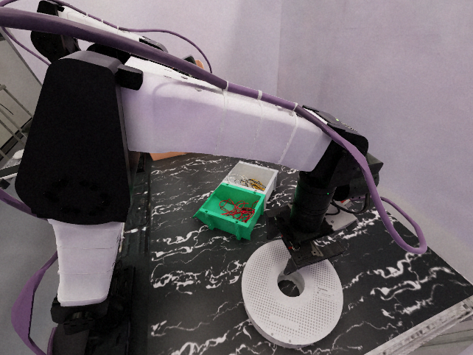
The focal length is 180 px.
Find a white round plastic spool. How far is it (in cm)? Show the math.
Location: (276, 313)
Edge pixels: (242, 276), (339, 318)
Apparent span = √((339 - 242)² + (318 - 276)²) = 106 px
Physical span ≈ 19.2 cm
Depth = focal length × physical span / apparent span = 180 × 19.2 / 106 = 32.6 cm
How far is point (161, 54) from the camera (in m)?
0.114
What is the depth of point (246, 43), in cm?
88.5
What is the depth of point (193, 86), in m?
0.137
